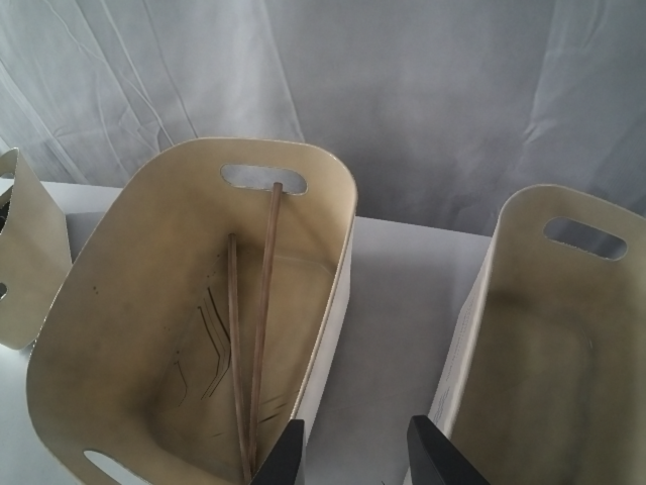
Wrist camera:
Q: I want to know how far the brown wooden chopstick located at [257, 382] is from point [504, 49].
A) 19.4 cm
B) 34.1 cm
A: B)
Q: Tell me how far into the scene the brown wooden chopstick located at [257, 382] sits, measured from the camera.
A) 23.9 cm
B) 11.7 cm
A: A)
Q: What's the distance from my viewpoint to point [504, 49]?
A) 90.8 cm
B) 45.1 cm
C) 182.6 cm
D) 22.4 cm
A: D)
